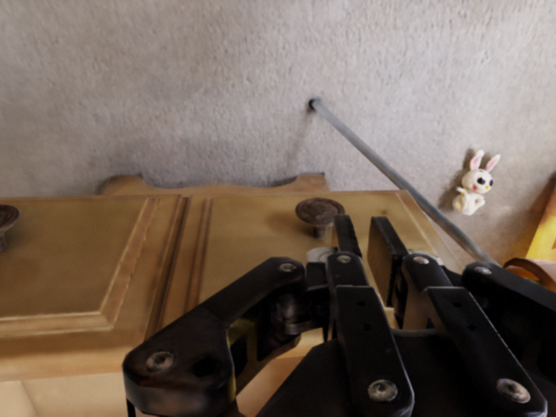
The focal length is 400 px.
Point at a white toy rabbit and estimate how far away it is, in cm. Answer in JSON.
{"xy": [471, 190], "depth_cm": 80.8}
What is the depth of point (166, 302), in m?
0.209
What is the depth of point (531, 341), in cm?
11.5
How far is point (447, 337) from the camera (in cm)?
9.3
